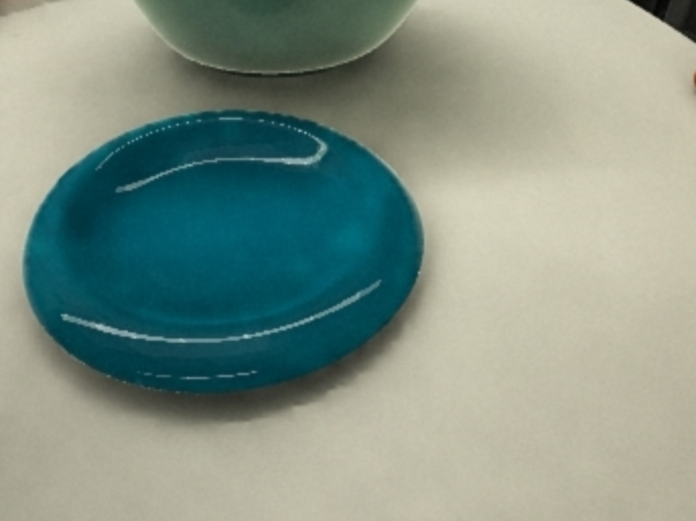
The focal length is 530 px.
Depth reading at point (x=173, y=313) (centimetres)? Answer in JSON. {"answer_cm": 11.2}
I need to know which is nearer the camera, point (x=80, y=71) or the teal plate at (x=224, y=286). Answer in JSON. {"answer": "teal plate at (x=224, y=286)"}
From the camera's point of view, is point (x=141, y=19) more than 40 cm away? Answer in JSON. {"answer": false}
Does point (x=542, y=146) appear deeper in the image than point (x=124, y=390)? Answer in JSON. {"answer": true}
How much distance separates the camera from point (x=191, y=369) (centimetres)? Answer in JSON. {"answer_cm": 9.7}
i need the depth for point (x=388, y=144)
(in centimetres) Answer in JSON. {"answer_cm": 17.4}
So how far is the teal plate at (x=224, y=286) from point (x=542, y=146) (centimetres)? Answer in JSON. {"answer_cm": 12.8}
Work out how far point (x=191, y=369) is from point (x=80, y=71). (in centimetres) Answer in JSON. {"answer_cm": 18.1}
